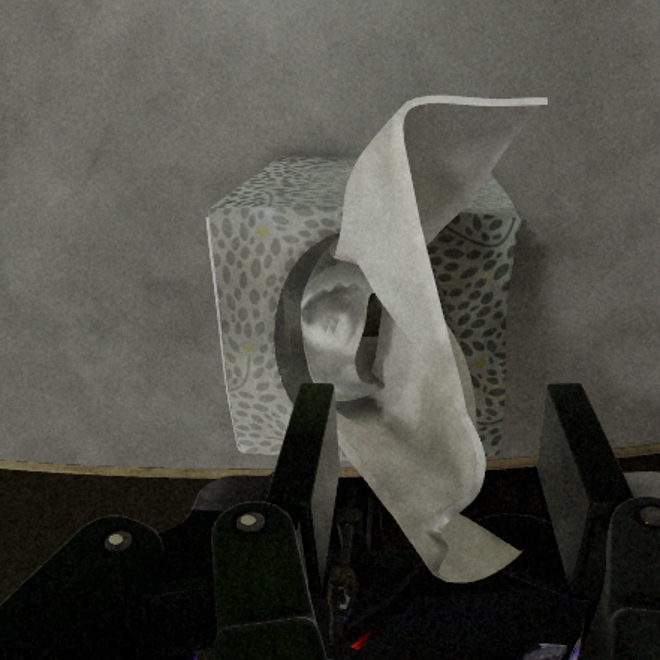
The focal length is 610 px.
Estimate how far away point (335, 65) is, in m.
0.311
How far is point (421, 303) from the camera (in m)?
0.110
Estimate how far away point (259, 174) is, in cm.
27.6
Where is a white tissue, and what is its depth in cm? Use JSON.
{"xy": [410, 210], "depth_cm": 10.7}
